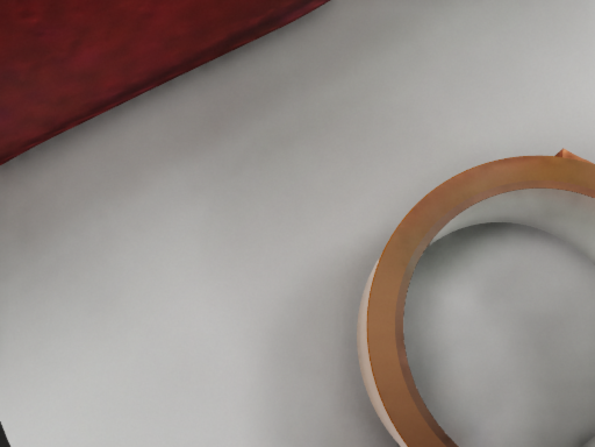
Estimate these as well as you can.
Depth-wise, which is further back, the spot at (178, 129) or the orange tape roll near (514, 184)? spot at (178, 129)
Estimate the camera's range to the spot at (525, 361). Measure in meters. 0.201
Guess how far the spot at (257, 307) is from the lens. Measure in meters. 0.207
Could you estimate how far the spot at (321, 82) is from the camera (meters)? 0.224
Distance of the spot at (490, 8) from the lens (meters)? 0.229
